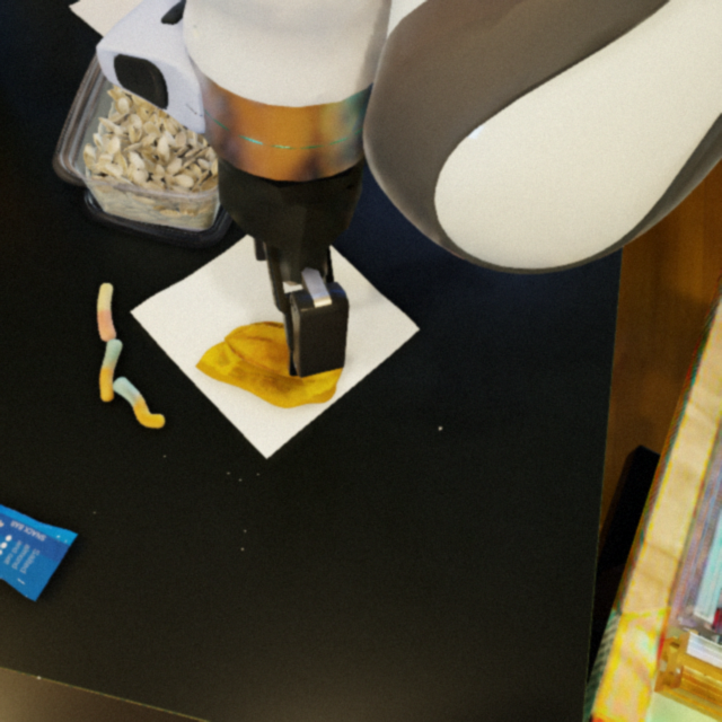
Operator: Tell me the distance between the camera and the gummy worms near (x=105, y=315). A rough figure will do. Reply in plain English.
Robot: 58 cm or so.
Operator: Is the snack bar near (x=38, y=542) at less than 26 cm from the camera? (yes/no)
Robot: No
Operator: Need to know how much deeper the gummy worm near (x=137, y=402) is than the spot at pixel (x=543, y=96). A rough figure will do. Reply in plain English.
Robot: Approximately 37 cm.
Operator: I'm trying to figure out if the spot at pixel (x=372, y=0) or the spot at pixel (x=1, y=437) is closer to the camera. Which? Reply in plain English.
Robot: The spot at pixel (x=372, y=0) is closer to the camera.
